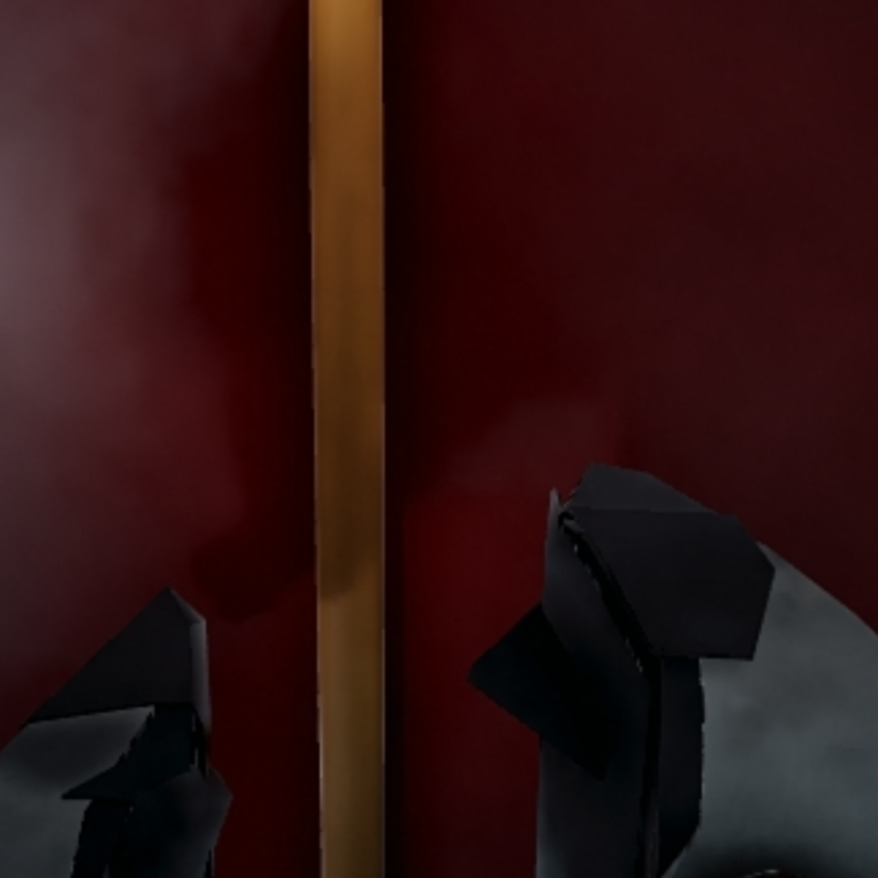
In the camera picture, the jaws need to travel toward the point at (345, 158) by going up.
From the end effector fingertips to the point at (323, 570) it is 12 millimetres.
Pointing the TCP at the point at (345, 413) means moving it in the image up.
Compared with the fingertips, the point at (345, 413) sits off to the side by 2 millimetres left.
